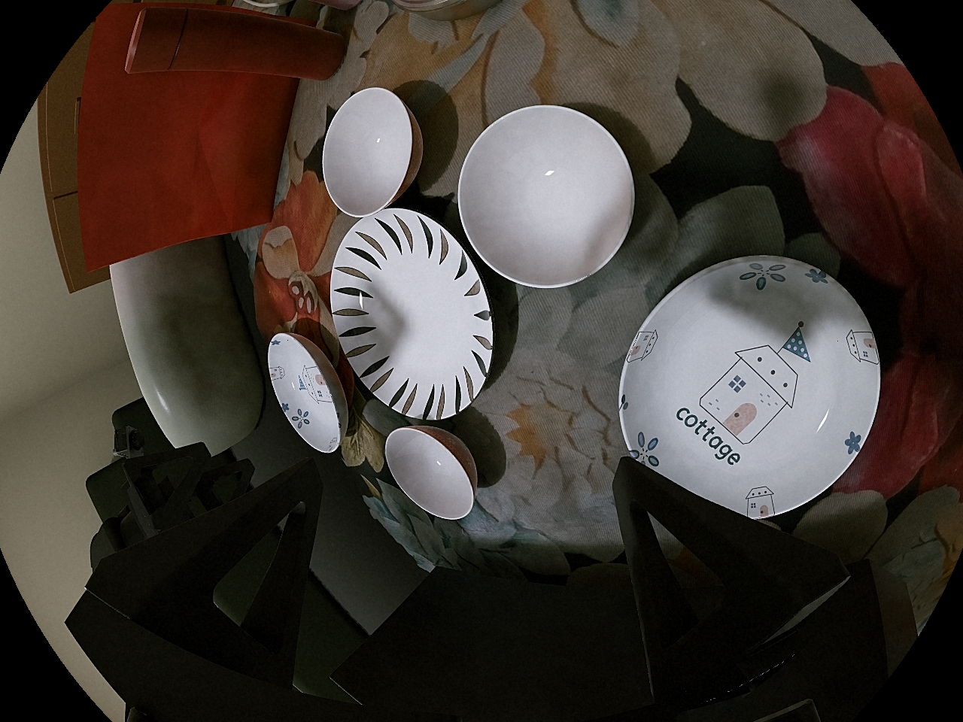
<question>fingertips—the red roll @ 245,47 distance?</question>
<answer>approximately 384 mm</answer>
<question>fingertips—the bowl @ 573,171 distance?</question>
<answer>approximately 201 mm</answer>
<question>fingertips—the white leaf pattern plate @ 429,357 distance?</question>
<answer>approximately 235 mm</answer>
<question>fingertips—the white cottage plate @ 790,416 distance?</question>
<answer>approximately 229 mm</answer>
<question>fingertips—point 554,27 distance?</question>
<answer>approximately 291 mm</answer>
<question>fingertips—point 582,495 distance?</question>
<answer>approximately 239 mm</answer>
<question>how much left or right till im lined up with point 411,343</question>
<answer>left by 56 mm</answer>
